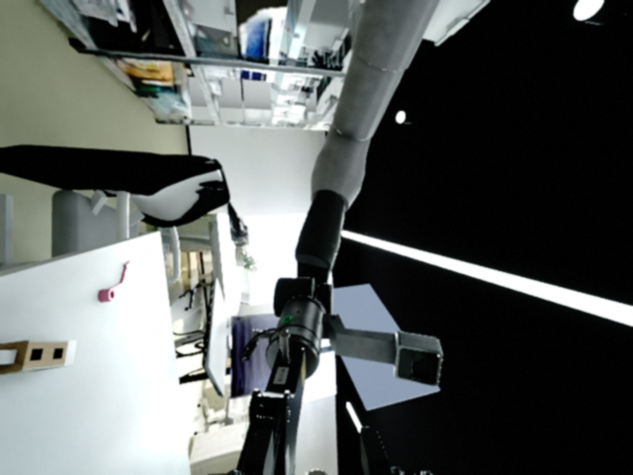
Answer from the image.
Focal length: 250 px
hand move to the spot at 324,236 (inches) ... 0.5 to the right, 4.6 up, 10.1 forward
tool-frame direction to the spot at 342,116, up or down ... up
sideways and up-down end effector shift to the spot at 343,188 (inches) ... 1.8 to the right, 7.7 up
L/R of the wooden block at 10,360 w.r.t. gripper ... left
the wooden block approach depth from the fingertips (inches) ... 4.8
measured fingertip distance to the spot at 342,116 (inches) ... 17.5
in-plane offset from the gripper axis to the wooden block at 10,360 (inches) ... 11.3 to the left, 0.5 down
